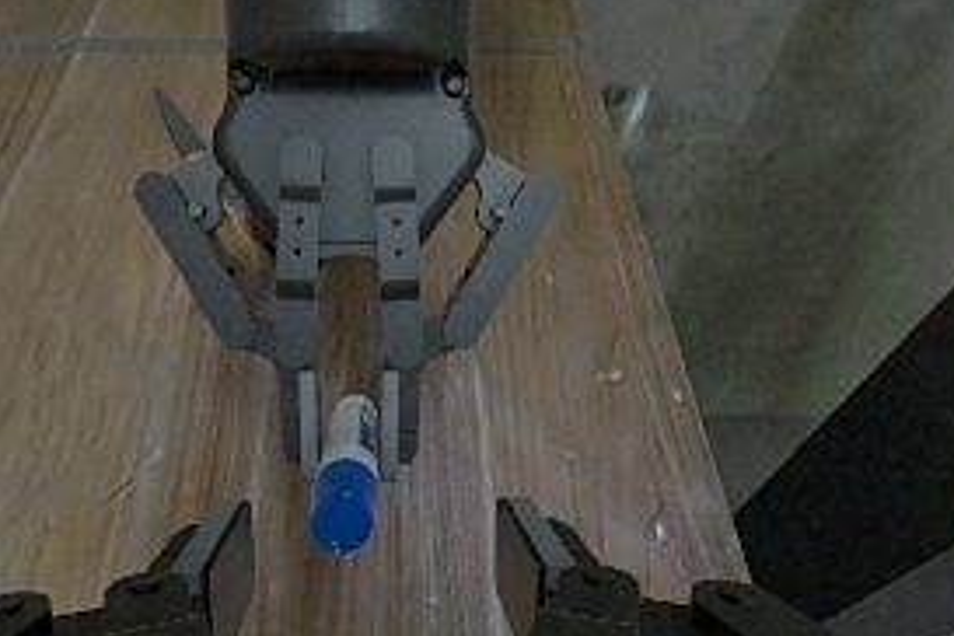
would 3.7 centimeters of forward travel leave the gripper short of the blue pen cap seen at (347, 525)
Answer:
no
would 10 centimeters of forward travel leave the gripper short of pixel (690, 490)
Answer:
yes
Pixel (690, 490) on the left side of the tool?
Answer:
no
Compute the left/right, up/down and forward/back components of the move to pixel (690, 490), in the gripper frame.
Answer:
right by 14.7 centimeters, down by 4.7 centimeters and forward by 16.9 centimeters
